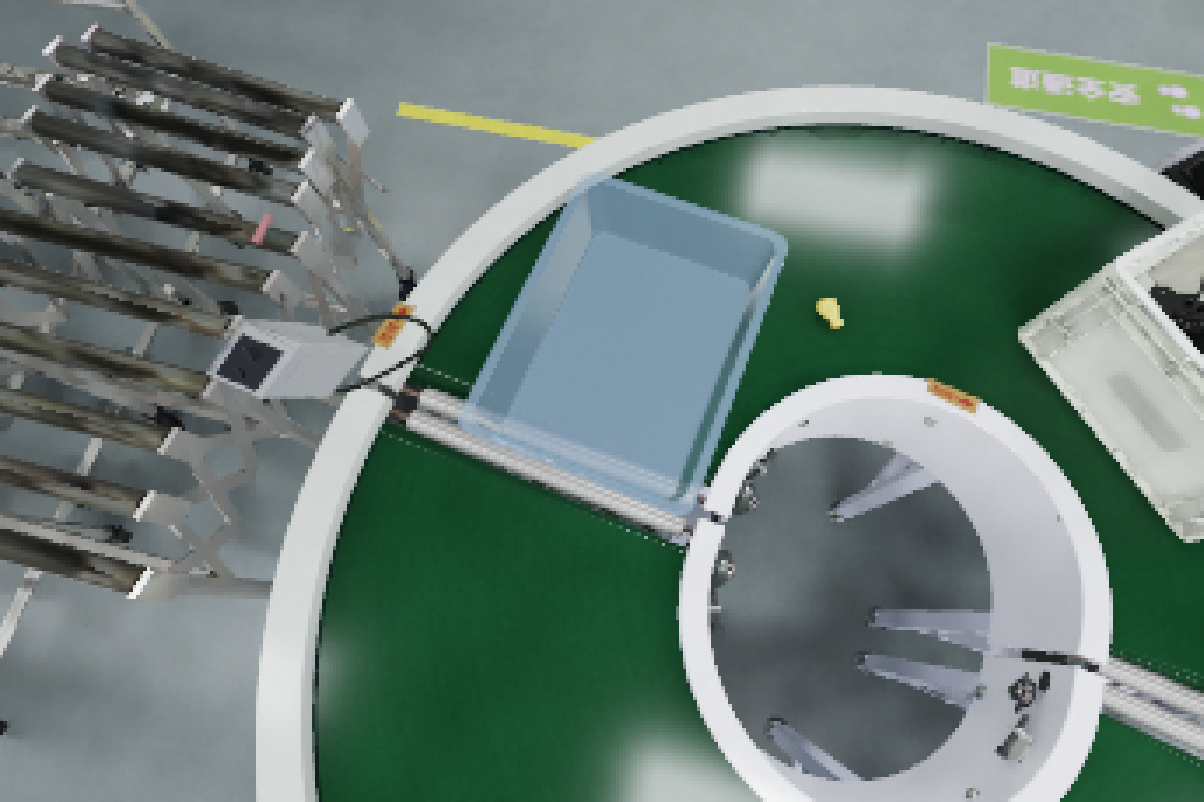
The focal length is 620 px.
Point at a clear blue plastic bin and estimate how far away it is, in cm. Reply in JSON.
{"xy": [645, 309], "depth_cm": 106.5}
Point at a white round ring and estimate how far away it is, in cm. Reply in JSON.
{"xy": [971, 453], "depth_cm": 104.0}
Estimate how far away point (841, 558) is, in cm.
172.6
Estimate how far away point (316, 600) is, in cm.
89.5
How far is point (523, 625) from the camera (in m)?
0.907
